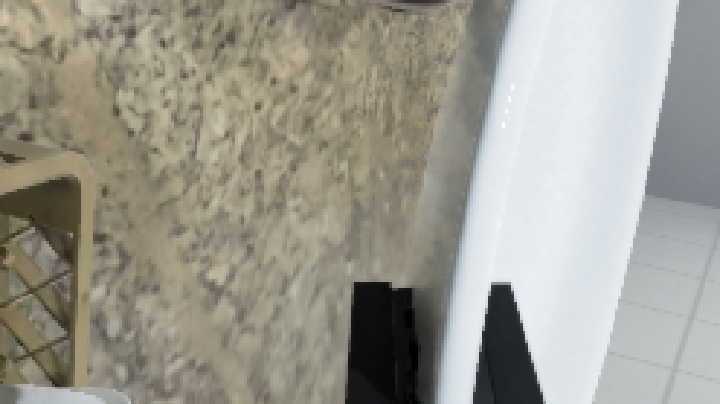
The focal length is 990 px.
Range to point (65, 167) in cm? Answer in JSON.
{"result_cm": 48.5}
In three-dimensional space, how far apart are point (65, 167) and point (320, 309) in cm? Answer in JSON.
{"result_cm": 66.4}
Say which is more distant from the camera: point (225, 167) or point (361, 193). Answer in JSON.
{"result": "point (361, 193)"}
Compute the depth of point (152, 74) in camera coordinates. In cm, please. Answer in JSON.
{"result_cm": 72.7}
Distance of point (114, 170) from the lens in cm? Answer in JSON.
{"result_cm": 70.8}
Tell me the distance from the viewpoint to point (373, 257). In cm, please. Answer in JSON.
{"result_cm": 125.3}
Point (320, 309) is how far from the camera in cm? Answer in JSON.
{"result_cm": 112.7}
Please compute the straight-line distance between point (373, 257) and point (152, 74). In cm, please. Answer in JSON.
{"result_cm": 57.7}
